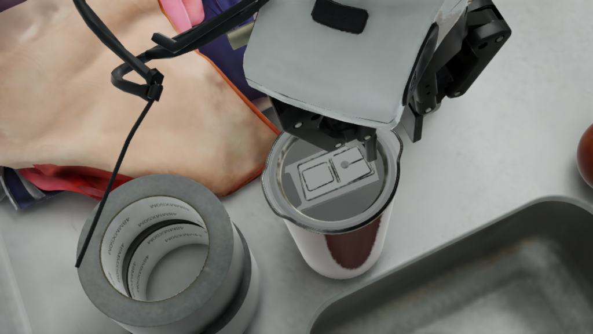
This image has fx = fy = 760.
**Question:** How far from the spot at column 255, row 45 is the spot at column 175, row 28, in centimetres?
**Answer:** 41.2 cm

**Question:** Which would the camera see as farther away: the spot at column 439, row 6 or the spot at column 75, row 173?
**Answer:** the spot at column 75, row 173

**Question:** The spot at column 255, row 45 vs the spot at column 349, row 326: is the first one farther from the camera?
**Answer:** no

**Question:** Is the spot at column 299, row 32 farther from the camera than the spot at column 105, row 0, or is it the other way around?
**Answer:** the spot at column 105, row 0

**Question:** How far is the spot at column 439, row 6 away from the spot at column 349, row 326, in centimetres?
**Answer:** 50.5 cm

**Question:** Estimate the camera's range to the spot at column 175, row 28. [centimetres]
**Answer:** 68.2 cm

